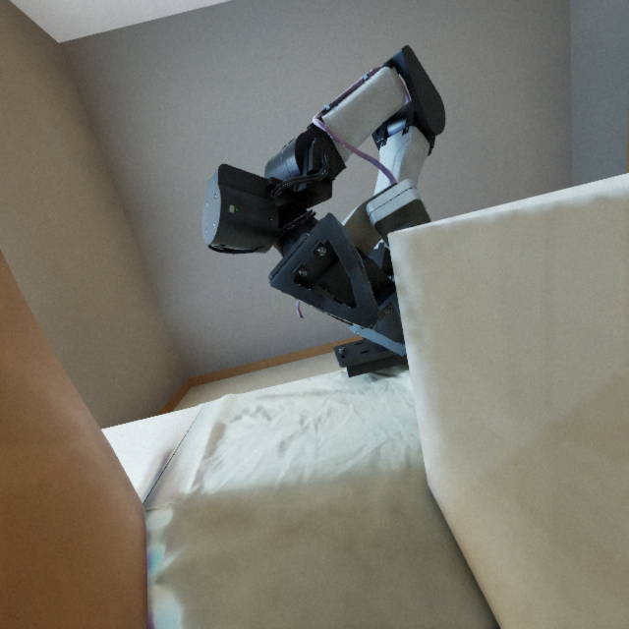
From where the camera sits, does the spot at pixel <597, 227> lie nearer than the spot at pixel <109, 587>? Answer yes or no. Yes.
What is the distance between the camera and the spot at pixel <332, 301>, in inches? 7.3 inches.
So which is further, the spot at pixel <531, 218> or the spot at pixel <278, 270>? The spot at pixel <278, 270>.
